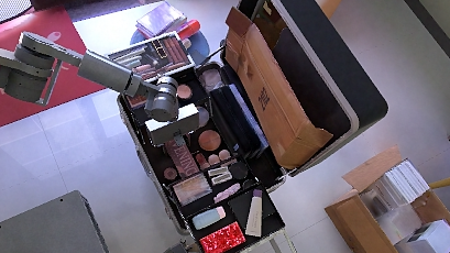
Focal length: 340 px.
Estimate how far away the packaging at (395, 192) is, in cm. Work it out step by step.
Real span ~ 15.4 cm
Opposite edges: (383, 176), (404, 205)
Span in the image = sqrt((404 - 383)**2 + (205 - 176)**2) = 36 px
Depth = focal length * real span / span in the image = 340 * 15.4 / 36 = 145.4 cm
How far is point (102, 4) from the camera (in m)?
2.006
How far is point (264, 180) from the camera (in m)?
1.236
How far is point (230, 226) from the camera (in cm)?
100.7
